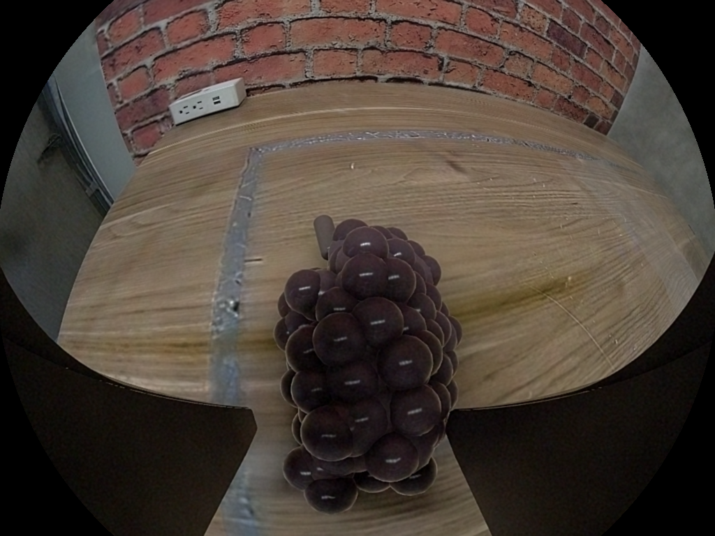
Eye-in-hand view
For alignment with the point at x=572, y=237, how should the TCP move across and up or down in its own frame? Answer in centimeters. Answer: right 21 cm / up 7 cm
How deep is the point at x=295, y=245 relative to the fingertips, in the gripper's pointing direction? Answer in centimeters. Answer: approximately 10 cm
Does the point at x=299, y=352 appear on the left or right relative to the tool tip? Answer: left
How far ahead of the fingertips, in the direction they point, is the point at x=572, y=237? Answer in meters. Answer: approximately 0.12 m
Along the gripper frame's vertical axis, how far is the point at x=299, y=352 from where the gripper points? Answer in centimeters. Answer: up 3 cm
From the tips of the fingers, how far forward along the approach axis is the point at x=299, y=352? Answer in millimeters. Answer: approximately 6 mm
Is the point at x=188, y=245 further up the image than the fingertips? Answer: yes
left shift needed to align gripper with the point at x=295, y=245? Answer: yes
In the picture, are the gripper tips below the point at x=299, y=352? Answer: yes
